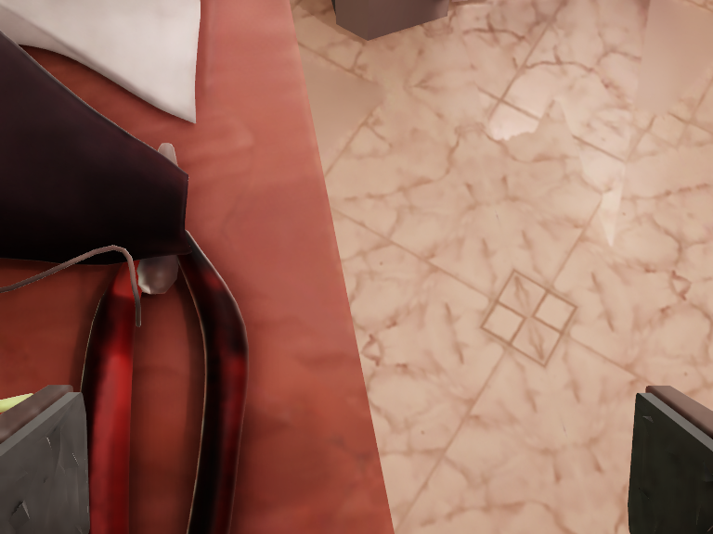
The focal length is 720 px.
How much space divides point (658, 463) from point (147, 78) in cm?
20.2

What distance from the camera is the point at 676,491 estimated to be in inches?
3.89

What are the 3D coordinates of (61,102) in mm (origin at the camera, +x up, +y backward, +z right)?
(49, -211, -87)

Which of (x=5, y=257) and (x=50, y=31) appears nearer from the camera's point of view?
(x=5, y=257)

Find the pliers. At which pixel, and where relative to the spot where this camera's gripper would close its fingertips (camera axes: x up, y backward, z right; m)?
[153, 273], offset (0.030, -0.094, -0.060)

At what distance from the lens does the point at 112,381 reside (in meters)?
0.197

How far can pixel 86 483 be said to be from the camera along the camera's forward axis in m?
0.115

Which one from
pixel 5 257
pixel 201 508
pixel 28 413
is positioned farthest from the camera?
pixel 5 257

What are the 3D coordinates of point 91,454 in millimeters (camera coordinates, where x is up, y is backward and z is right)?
(-49, -188, -70)

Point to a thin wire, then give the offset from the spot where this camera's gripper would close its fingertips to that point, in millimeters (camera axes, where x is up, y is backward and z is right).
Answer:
[125,252], offset (35, -71, -61)

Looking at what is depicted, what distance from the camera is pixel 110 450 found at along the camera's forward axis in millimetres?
190

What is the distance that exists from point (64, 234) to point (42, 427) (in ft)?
0.372

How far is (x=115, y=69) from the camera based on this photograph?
0.802 ft

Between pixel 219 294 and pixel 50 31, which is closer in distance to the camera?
pixel 219 294

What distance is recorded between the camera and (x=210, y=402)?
19.6 cm

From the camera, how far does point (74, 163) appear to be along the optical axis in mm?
200

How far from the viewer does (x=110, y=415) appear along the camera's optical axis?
0.193m

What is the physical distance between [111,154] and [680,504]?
0.546ft

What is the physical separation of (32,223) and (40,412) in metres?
0.111
